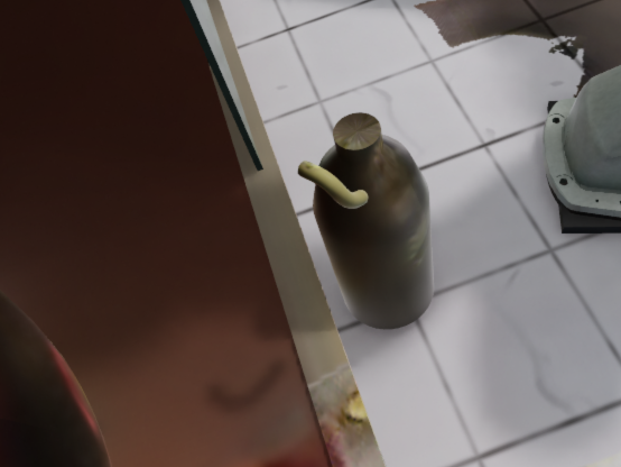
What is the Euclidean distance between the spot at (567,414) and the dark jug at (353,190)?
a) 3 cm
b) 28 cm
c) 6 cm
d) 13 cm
b
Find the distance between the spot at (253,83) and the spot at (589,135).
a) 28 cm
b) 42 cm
b
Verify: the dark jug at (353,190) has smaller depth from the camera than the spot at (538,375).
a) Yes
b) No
a
